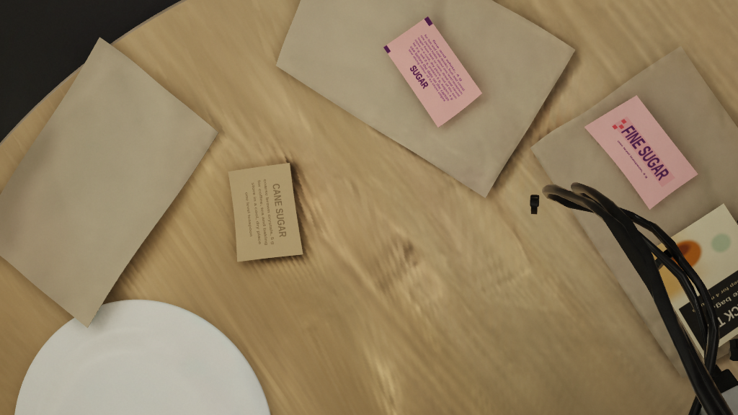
Q: How far is pixel <86, 378> located from the beige paper at <94, 202>?
A: about 4.7 inches
Q: Find the depth of the small tan packet at <277, 217>.
A: about 27.5 inches
Q: What's the camera's distance to the pink paper sugar packet at <423, 52>?
A: about 26.5 inches
Q: What is the distance between the camera and the beige paper at <94, 202>?
A: about 28.9 inches
Q: From where this photo was taken, how far away is pixel <478, 276>?
A: about 26.4 inches
Q: distance camera pixel <86, 378>
A: about 28.6 inches
Q: How far from the camera would you say pixel <98, 295> is?
A: about 28.6 inches
Q: distance camera pixel <432, 160>
A: about 26.5 inches
